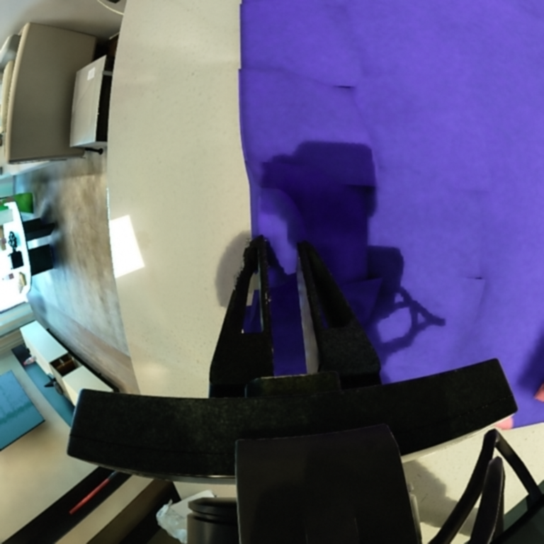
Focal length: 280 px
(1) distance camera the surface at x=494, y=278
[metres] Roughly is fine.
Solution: approximately 0.15 metres
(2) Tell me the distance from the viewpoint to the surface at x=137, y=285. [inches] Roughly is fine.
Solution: approximately 12 inches
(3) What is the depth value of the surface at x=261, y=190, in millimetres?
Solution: approximately 117 millimetres
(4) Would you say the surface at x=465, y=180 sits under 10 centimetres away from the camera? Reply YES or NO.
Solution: NO
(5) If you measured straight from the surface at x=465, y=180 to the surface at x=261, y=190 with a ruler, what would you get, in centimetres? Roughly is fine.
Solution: approximately 13 centimetres
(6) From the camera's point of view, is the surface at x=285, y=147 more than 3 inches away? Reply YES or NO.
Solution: YES
